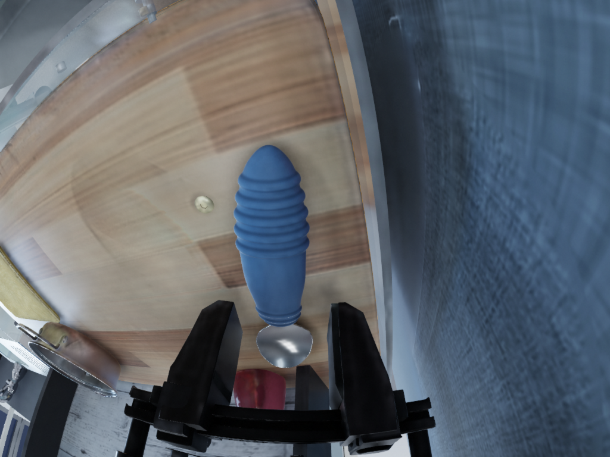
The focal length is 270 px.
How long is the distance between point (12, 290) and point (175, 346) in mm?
153

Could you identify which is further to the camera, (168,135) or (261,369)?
(261,369)

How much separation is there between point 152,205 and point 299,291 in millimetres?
64

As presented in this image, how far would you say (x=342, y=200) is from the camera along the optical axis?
91 mm

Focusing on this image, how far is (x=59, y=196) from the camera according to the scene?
0.280 ft

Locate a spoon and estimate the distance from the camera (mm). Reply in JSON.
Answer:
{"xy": [279, 281], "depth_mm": 89}

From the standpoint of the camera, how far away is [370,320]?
138mm

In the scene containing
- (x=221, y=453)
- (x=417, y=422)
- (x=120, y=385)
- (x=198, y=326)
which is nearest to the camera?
(x=417, y=422)

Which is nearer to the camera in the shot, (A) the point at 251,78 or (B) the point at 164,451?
(A) the point at 251,78

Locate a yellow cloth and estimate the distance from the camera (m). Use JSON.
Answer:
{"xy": [33, 306], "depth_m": 0.132}

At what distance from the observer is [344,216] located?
96 millimetres

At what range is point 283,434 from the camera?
0.062 meters

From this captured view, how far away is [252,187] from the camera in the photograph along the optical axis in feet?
0.245

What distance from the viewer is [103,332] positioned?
0.516ft

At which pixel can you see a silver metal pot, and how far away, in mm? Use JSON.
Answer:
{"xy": [62, 341], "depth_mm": 144}

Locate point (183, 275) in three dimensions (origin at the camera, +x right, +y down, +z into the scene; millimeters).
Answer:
(-55, 21, 114)

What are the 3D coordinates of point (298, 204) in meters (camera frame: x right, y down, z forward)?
(-0.002, -0.007, 0.080)

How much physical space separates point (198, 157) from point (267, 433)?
86 mm

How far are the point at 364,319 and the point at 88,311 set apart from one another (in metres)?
0.180

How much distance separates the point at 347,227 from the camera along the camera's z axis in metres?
0.099
